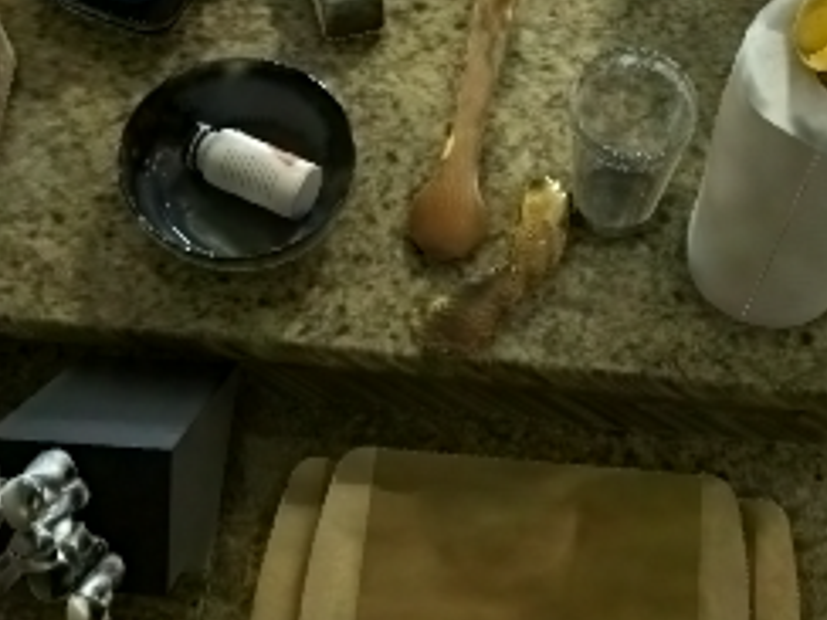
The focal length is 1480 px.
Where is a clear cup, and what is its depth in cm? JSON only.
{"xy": [611, 177], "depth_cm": 114.8}
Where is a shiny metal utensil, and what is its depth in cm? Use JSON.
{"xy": [96, 594], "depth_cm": 96.4}
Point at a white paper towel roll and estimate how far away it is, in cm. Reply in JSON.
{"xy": [801, 188], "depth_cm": 103.2}
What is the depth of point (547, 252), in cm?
123.6
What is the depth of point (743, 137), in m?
1.034
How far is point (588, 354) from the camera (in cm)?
121.3
